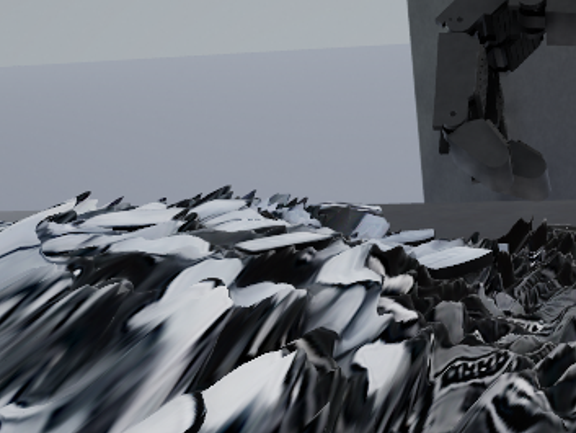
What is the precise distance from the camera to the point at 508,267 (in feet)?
2.582

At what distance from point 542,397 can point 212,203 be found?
33.2 centimetres

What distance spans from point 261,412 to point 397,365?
0.087 meters

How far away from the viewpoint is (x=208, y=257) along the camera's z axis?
0.647m

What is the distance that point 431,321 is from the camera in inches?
25.85

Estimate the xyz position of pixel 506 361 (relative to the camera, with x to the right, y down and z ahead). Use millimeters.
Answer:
(106, 70, 601)

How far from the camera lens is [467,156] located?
55.5 cm

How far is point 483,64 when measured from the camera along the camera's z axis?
0.577 meters

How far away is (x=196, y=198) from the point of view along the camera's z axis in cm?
93.5

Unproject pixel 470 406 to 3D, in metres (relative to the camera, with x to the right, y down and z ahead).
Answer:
(0.084, 0.088, 0.575)

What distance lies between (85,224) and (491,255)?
0.245m

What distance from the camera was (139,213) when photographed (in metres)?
0.723

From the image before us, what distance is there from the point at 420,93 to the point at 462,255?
0.466m

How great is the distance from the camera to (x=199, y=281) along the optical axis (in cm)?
61.5

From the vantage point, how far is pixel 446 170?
1192mm

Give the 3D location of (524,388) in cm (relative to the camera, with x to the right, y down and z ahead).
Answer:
(10.5, 7.6, 54.9)

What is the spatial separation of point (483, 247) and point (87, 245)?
254mm

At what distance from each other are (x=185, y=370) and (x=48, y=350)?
0.059 meters
